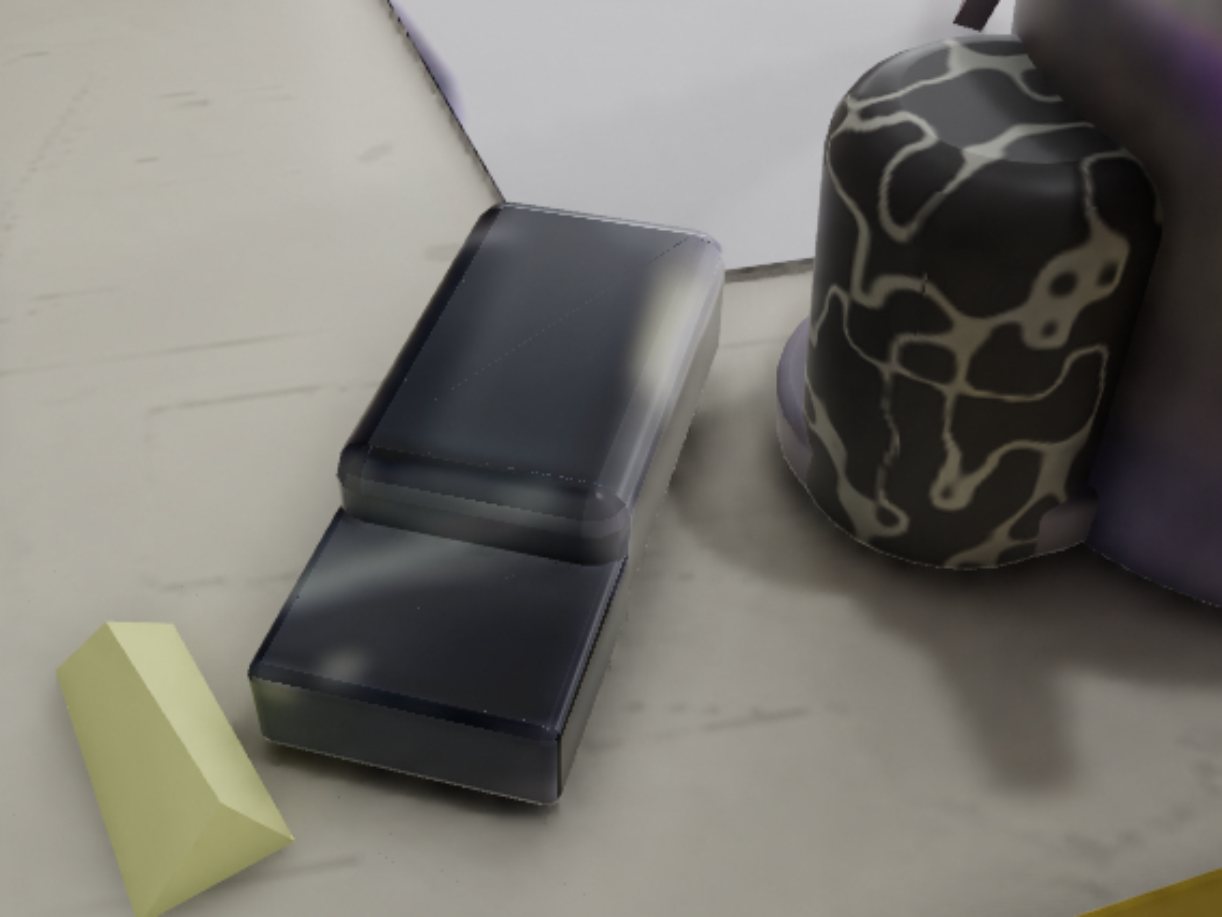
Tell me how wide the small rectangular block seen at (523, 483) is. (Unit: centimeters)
4.7cm

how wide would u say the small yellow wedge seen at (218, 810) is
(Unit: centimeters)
2.0cm

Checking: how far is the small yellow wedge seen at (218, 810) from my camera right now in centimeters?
20.3cm

